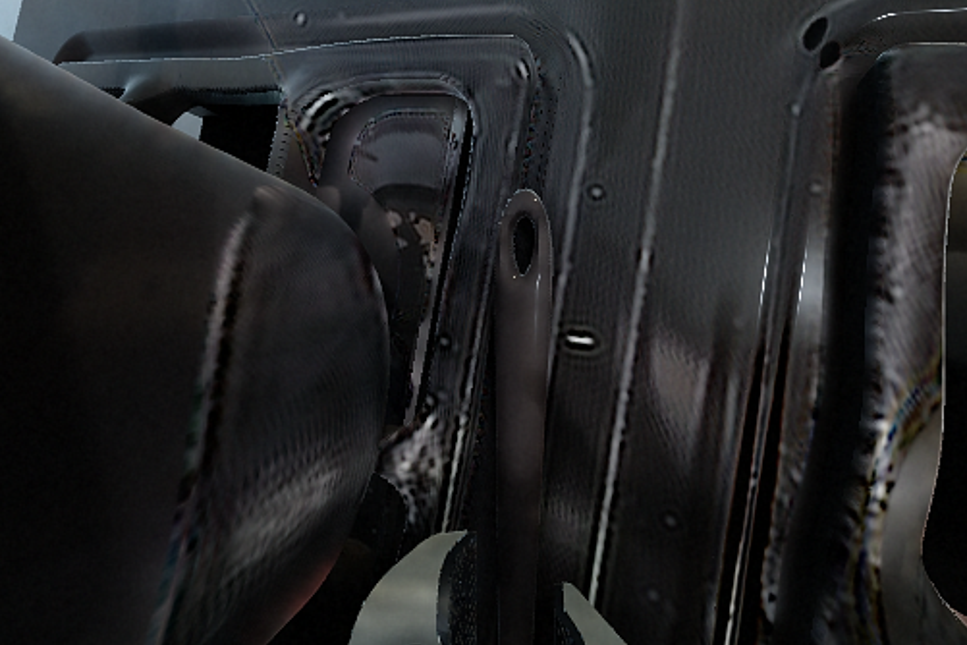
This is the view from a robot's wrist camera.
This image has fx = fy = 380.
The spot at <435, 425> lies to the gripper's left.
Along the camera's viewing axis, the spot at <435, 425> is 13.5 centimetres out.
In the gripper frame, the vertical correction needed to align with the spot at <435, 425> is 5.0 centimetres up.
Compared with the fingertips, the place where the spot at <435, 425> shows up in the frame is higher.
